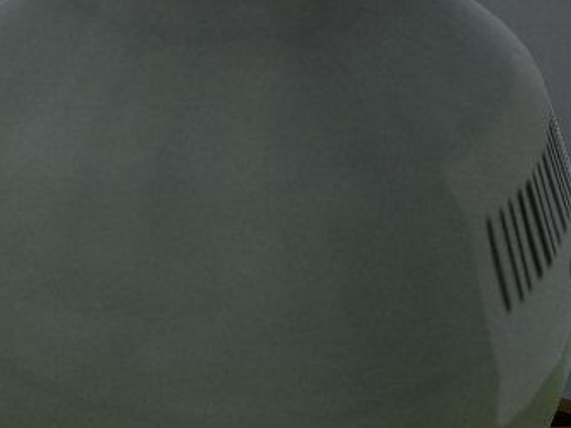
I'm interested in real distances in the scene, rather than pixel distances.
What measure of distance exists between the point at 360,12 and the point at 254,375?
2.1 cm

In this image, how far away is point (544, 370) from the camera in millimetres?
49

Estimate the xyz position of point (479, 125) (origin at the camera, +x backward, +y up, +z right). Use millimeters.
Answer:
(-43, 5, 11)

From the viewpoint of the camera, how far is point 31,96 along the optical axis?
0.133 feet

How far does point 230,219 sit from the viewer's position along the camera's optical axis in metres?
0.037

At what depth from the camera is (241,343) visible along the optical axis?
3.7cm

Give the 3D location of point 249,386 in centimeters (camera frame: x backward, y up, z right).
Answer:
(-3.8, -0.9, -0.2)

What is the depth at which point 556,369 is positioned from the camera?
51mm

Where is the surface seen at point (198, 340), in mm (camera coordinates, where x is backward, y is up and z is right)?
(-37, -7, -5)

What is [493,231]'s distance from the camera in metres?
0.042

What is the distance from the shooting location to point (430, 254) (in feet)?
0.130

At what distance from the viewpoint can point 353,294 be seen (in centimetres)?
3.8

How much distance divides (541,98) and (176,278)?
0.093 ft

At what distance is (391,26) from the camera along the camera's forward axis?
0.043 metres
